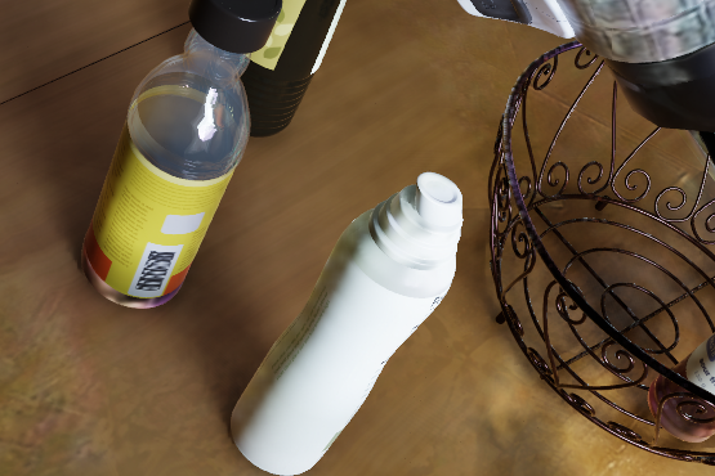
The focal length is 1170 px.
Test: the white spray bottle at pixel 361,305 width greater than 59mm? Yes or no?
No
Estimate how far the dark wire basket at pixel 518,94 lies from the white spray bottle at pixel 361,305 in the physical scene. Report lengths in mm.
About 272mm
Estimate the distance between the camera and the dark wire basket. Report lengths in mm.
About 711mm
